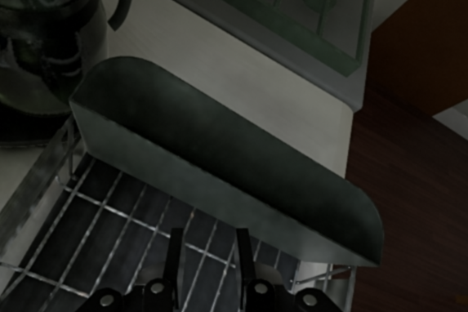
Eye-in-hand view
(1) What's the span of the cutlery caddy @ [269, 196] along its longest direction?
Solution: 320 mm
